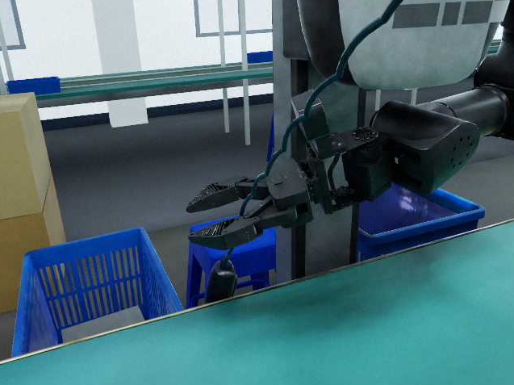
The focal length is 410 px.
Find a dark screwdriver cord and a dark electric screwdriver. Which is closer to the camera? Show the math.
Dark screwdriver cord: at (388, 11), depth ≈ 24.9 cm
Dark electric screwdriver: at (217, 286), depth ≈ 62.2 cm
Depths: 24.9 < 62.2
Closer to the camera: dark screwdriver cord
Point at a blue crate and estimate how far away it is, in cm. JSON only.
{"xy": [36, 332], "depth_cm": 118.8}
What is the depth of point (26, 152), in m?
1.596
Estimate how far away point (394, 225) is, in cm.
156.4
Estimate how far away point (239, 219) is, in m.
0.531
